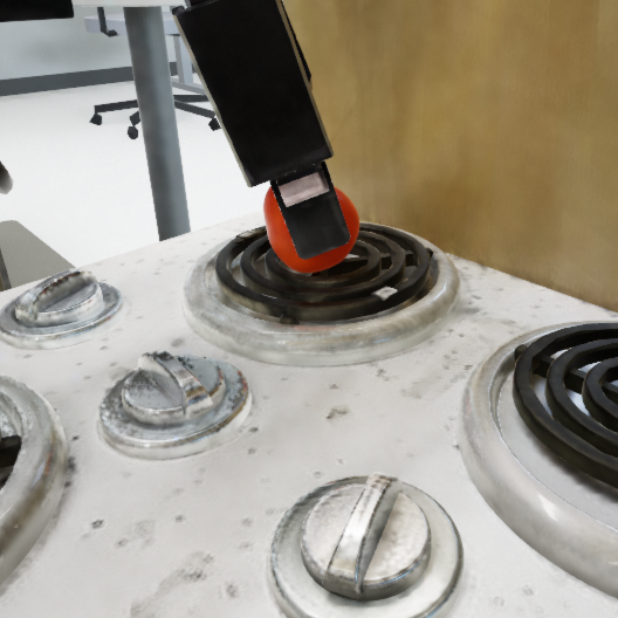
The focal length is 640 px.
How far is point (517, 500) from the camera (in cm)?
18.0
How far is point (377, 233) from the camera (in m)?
0.34
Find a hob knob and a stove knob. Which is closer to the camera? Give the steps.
Hob knob: pixel (349, 562), depth ~ 15.3 cm
Stove knob: pixel (76, 297), depth ~ 28.1 cm
Depths: 15.3 < 28.1
Closer to the camera: hob knob
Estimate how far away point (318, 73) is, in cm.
38.0
